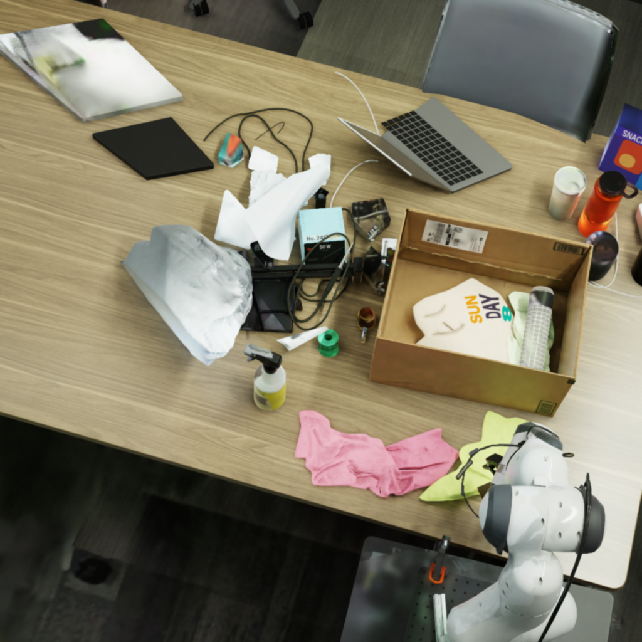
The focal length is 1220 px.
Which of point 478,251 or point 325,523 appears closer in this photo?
point 478,251

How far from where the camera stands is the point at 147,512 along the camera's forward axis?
3580 millimetres

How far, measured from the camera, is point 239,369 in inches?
119.71

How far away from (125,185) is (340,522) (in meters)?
1.161

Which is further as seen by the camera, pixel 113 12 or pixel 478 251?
pixel 113 12

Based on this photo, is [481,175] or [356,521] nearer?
[481,175]

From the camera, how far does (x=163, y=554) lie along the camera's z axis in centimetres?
352.9

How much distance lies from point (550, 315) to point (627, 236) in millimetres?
343

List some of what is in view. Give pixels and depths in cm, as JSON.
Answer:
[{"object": "laptop", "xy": [424, 133], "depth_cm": 333.6}, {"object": "crumpled plastic bag", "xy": [179, 288], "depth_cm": 285.7}, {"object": "curled white paper sheet", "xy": [281, 230], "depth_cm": 306.1}, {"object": "pink cloth", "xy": [386, 465], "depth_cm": 290.8}, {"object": "silvery-white slab", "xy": [69, 66], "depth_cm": 338.0}, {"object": "flat black slab", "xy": [151, 150], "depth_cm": 328.0}]

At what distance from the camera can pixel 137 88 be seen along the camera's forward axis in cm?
335.6

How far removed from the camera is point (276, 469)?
9.627 feet

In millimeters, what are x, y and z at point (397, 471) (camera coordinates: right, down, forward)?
(183, 357, 2911)

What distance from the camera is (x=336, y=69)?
3.437 metres

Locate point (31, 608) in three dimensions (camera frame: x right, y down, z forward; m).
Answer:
(-0.818, 0.811, 3.453)

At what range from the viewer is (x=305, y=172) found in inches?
123.19

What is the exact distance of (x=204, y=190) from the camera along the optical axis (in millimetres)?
3255

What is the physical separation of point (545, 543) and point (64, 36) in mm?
2081

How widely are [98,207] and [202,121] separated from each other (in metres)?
0.382
